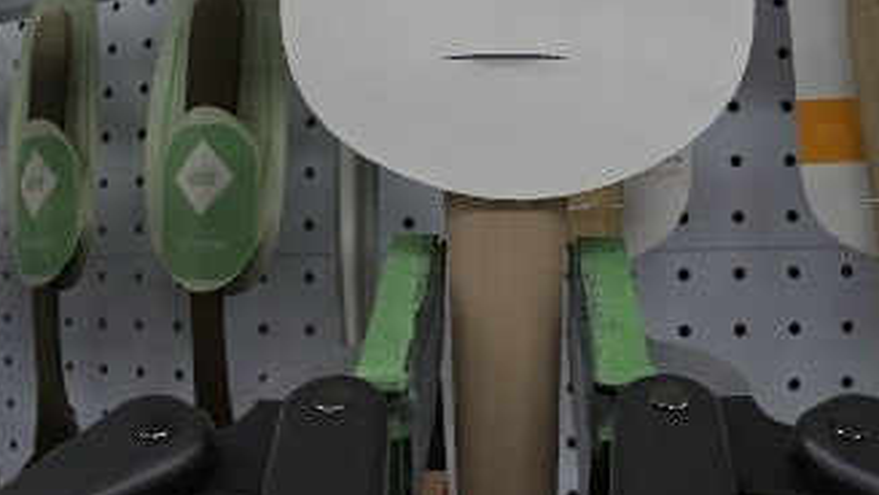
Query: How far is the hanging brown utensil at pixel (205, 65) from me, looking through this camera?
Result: 319 mm
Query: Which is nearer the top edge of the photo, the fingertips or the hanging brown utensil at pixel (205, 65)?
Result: the hanging brown utensil at pixel (205, 65)
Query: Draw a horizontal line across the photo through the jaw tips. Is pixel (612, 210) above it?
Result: yes
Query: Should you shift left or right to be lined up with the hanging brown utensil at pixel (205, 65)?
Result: left
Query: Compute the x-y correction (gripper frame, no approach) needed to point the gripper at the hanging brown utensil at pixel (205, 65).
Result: 131 mm left, then 11 mm down
